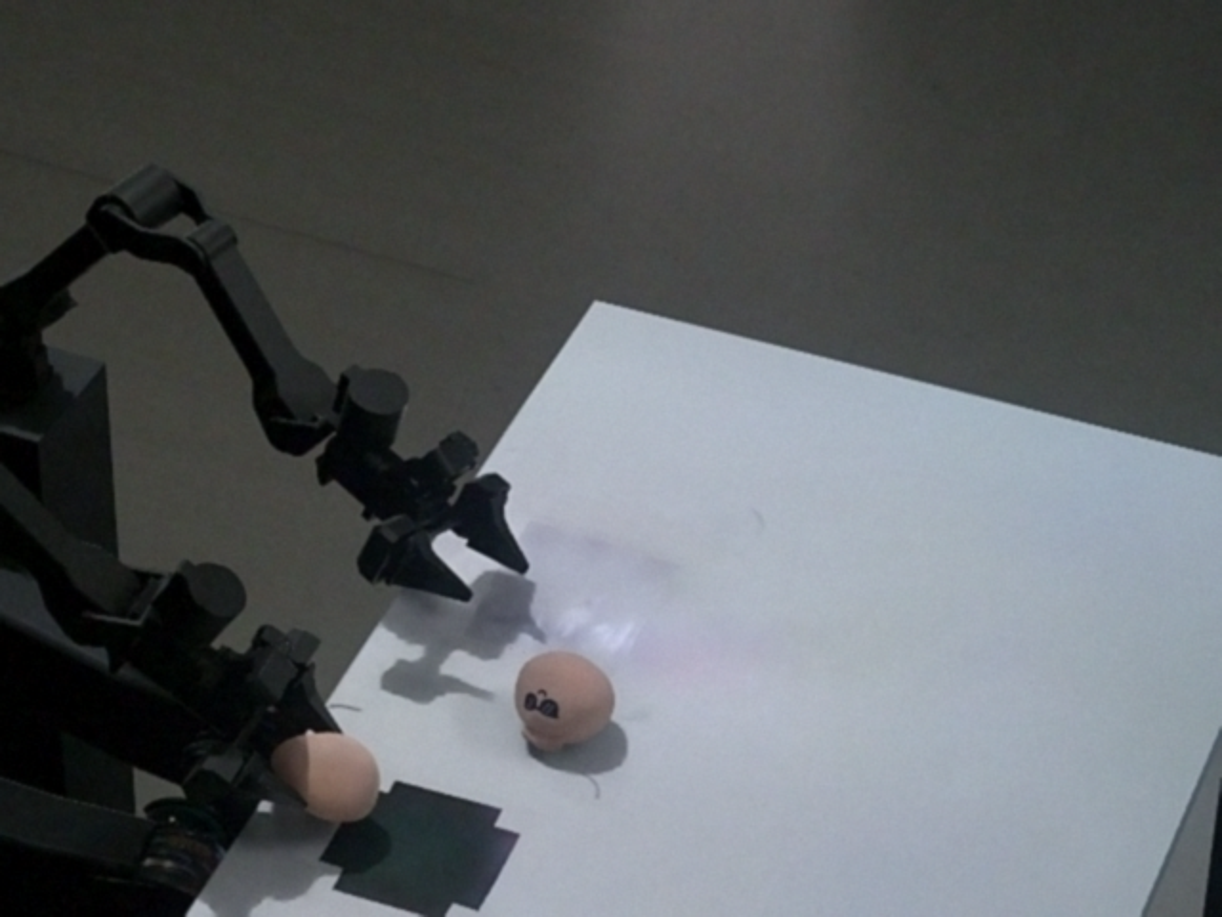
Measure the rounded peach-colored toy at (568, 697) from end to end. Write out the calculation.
Actual size: about 9.1 cm
Endpoints: (516, 708), (612, 688)
Apparent size = sqrt((612 - 516)^2 + (708 - 688)^2) = 98 px
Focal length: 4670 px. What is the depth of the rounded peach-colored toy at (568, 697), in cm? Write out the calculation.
Distance = focal length * actual size / apparent size = 4670 * 9.1 / 98 = 433.6 cm
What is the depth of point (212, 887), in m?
4.122
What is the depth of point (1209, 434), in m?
5.821
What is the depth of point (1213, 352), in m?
5.950
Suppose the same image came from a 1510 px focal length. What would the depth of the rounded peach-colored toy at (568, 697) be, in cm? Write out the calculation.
Distance = focal length * actual size / apparent size = 1510 * 9.1 / 98 = 140.2 cm
